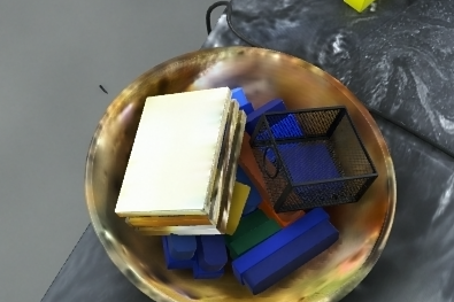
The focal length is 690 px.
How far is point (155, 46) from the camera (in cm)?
218.1
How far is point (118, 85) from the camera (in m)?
2.11
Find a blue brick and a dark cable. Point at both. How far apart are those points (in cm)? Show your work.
Blue brick: at (263, 257), depth ~ 79.4 cm
Dark cable: at (391, 121), depth ~ 92.3 cm
Difference across the image ~ 24.5 cm
Depth difference = 92.3 - 79.4 = 12.9 cm
Straight-line distance = sqrt(difference across the image**2 + depth difference**2) = sqrt(24.5**2 + 12.9**2) = 27.7 cm
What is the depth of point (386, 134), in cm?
92.0
